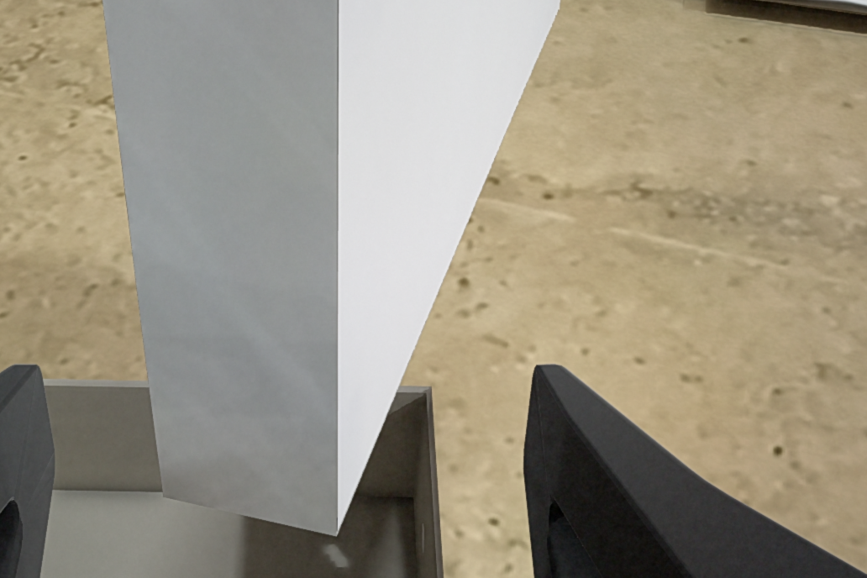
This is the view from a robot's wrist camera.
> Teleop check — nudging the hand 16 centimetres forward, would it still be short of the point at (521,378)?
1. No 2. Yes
2. Yes
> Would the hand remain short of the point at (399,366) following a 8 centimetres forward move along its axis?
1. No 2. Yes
1. No
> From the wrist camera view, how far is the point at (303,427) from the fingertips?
2.0 centimetres
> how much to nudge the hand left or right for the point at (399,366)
right by 1.5 centimetres
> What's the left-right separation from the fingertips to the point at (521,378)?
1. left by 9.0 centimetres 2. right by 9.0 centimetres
2. right by 9.0 centimetres
